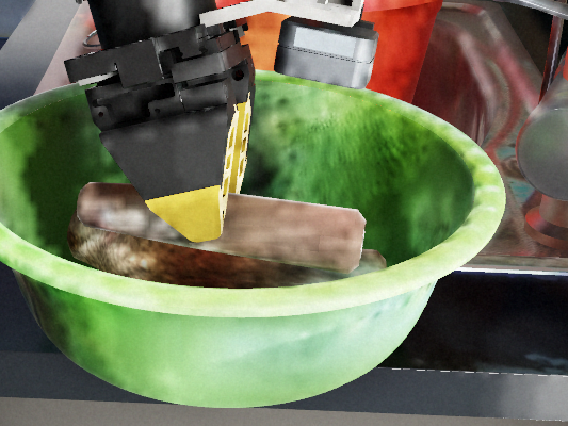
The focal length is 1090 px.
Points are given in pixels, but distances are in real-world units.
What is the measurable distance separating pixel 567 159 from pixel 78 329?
31.0 centimetres

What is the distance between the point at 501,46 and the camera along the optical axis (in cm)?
104.1

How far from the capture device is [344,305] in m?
0.441

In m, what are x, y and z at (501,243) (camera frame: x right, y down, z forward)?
(0.139, 0.019, 0.697)

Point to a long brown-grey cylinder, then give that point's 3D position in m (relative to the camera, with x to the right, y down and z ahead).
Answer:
(327, 249), at (0.020, 0.017, 0.509)

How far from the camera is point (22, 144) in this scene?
0.589 metres

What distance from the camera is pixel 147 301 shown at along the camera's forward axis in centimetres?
43.2

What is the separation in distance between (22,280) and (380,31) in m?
0.416

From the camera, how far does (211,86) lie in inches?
18.94

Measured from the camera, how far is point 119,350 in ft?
1.583

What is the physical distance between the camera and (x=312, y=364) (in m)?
0.487

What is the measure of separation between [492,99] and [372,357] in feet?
1.541

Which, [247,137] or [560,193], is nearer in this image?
[247,137]

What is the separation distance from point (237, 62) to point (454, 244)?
0.128m

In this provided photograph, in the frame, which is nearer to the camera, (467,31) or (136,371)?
(136,371)

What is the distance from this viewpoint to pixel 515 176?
79.0 cm

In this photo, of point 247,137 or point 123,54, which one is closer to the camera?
point 123,54

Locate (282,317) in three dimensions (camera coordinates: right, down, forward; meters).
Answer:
(0.000, 0.044, 0.459)
